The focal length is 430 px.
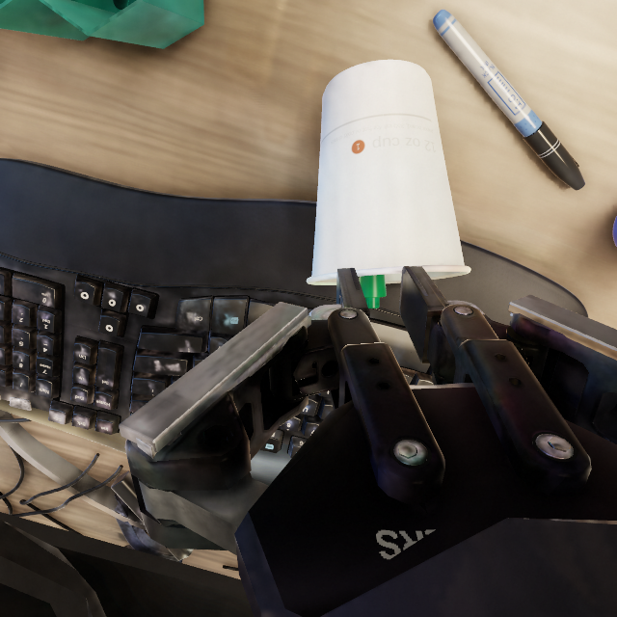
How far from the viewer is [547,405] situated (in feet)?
0.28

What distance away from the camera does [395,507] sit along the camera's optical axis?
0.236 ft

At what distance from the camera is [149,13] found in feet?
0.66

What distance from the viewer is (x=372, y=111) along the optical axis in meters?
0.21

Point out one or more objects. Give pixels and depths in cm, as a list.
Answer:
- marker [469, 56]: 24.7 cm
- white cup [373, 230]: 20.9 cm

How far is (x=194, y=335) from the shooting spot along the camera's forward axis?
0.31m

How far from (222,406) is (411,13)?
25.9 cm

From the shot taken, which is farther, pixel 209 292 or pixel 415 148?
pixel 209 292

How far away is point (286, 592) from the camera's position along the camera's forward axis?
60mm

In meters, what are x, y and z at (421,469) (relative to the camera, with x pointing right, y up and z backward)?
(0.019, -0.026, -0.071)

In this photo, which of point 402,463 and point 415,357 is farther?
point 415,357

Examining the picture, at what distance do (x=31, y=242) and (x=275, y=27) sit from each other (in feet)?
0.71

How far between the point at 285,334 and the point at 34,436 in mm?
440

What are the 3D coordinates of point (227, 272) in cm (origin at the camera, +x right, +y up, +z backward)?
(-5.7, 2.5, -30.2)

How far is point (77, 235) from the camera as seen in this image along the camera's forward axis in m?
0.30

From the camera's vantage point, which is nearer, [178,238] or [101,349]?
[178,238]

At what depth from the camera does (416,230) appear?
0.681ft

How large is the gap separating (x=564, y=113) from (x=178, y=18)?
23.0 cm
